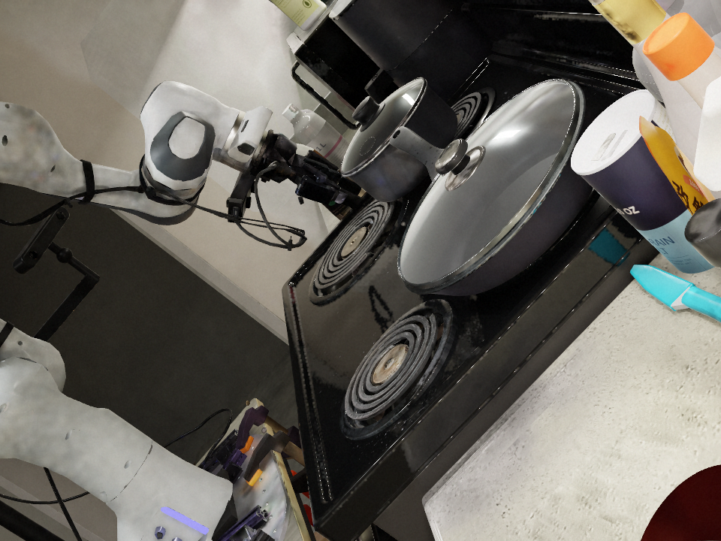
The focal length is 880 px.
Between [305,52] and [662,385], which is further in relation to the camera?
[305,52]

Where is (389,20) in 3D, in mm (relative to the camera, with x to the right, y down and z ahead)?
(49, -422, 1481)

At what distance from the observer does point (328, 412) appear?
3.449 ft

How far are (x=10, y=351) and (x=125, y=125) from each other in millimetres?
1209

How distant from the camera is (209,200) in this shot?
7.903 ft

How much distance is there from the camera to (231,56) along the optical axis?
2294 mm

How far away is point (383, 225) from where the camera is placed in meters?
1.328

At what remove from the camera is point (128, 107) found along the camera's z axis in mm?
2301

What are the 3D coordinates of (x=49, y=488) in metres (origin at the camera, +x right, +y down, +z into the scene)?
(-0.962, 0.676, 2.706)

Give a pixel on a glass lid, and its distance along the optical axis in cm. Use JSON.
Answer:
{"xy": [470, 182], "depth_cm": 88.3}

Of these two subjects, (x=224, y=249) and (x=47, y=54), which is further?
(x=224, y=249)

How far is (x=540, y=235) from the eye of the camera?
0.816 meters

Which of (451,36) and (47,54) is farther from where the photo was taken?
(47,54)

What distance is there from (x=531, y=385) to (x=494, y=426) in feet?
0.174

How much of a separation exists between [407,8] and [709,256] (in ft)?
3.511

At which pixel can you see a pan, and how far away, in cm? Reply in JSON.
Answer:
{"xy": [553, 220], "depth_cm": 81.4}

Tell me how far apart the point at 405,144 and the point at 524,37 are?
0.265 meters

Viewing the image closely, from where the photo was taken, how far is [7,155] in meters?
1.165

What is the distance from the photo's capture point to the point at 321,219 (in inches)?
97.13
